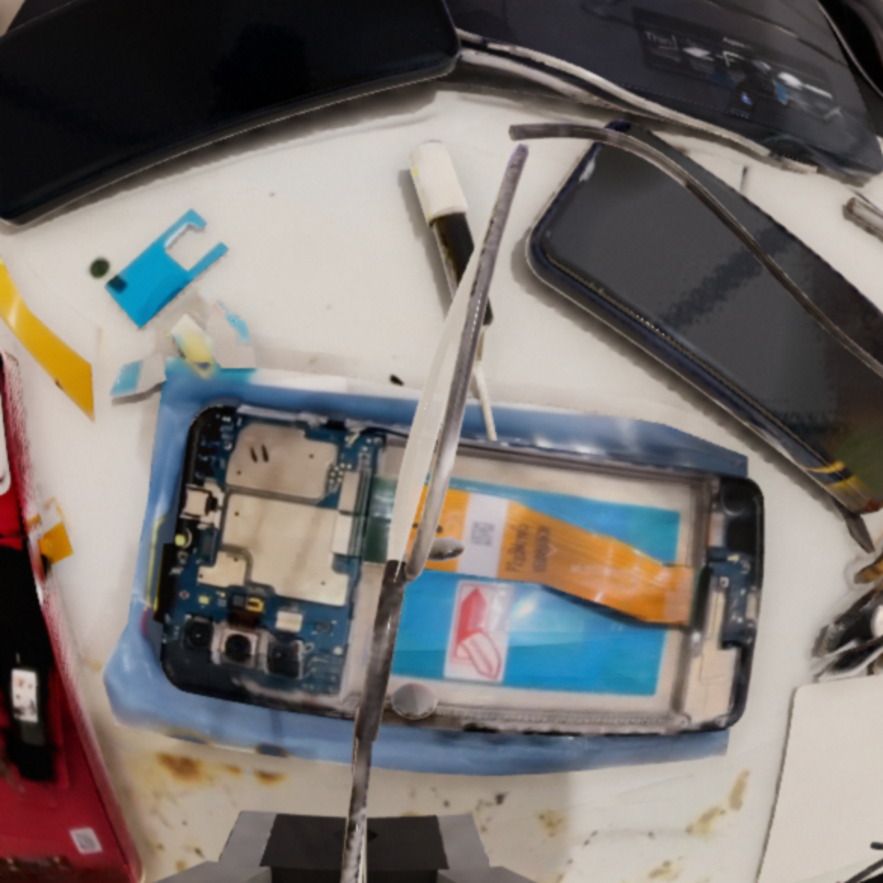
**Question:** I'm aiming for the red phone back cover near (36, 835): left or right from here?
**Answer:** left

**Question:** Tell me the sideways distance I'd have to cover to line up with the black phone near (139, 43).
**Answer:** left by 0.075 meters

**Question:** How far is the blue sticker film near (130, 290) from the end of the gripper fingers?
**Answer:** around 0.152 meters

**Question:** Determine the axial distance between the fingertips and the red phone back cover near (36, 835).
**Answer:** around 0.066 meters

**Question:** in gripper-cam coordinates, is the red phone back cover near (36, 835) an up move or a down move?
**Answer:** down

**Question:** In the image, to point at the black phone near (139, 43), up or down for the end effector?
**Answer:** up

